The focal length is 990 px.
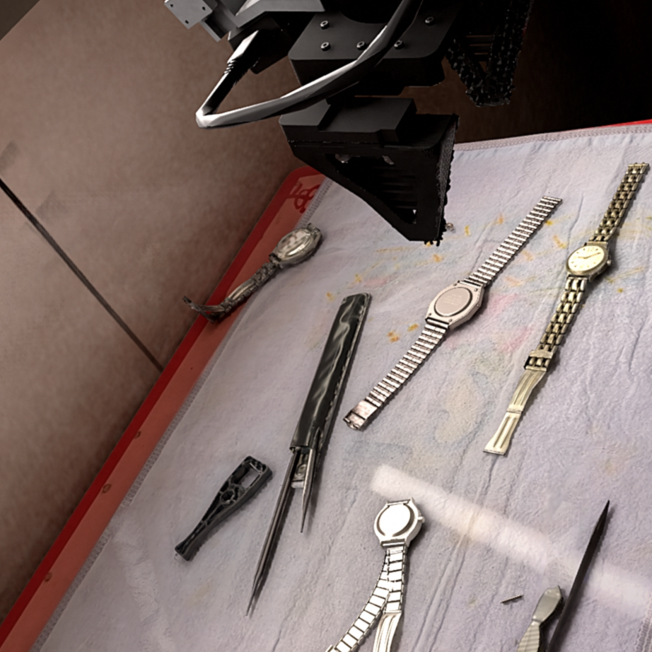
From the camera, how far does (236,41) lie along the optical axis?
0.46m

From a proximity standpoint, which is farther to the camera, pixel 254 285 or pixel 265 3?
pixel 254 285

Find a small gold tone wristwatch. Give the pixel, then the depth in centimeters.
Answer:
(593, 254), 61.7 centimeters

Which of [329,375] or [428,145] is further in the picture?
[329,375]

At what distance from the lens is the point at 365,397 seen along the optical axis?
0.63 m

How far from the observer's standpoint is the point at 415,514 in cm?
53.9

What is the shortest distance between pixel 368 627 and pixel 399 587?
26 millimetres

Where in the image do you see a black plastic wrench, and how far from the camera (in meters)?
(220, 511), 0.613 meters

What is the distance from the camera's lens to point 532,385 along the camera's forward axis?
22.46 inches

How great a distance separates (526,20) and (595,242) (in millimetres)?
206

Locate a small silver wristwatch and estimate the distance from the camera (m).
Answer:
[407, 525], 0.535 m

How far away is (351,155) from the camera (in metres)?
0.40

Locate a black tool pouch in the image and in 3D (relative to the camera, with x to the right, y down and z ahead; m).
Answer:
(352, 310), at (0.018, -0.011, 0.691)

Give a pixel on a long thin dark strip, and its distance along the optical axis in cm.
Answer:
(575,590), 46.8 cm

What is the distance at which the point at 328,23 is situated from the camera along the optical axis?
39.9cm

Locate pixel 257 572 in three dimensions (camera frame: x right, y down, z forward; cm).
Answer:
(-3.9, 14.1, 56.6)

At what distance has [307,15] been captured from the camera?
44.4 centimetres

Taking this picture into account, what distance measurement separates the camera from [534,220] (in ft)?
2.22

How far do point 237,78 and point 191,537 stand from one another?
29.9 cm

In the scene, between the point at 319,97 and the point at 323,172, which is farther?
the point at 323,172

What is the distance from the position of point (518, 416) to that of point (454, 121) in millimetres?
230

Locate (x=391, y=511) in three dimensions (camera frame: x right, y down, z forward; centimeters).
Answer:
(3.6, 10.2, 54.7)
